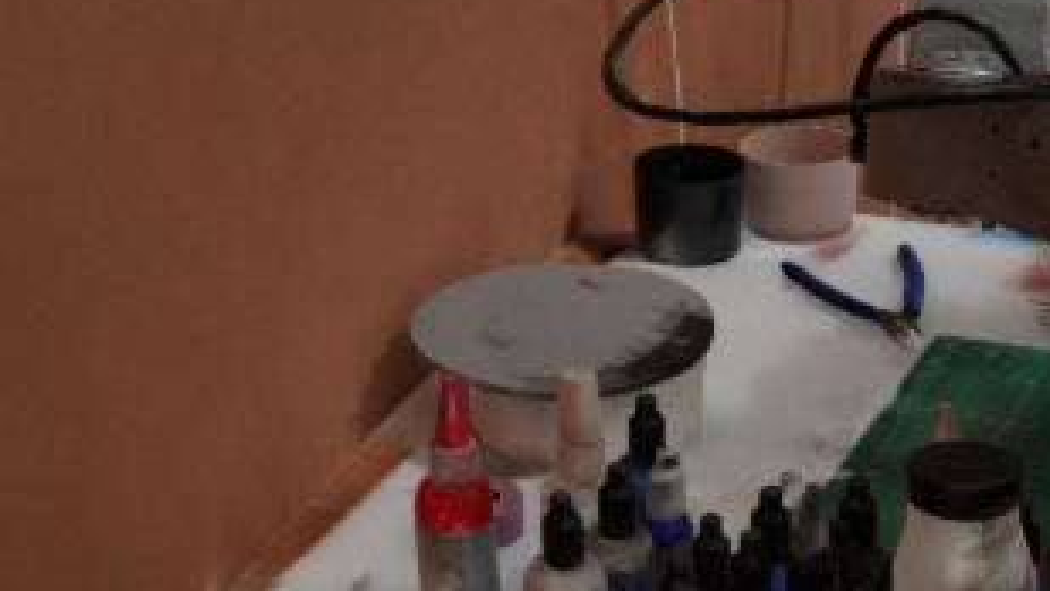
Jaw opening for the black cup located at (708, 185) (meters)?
Around 0.06 metres

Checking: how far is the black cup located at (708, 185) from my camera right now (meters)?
Around 1.46 metres

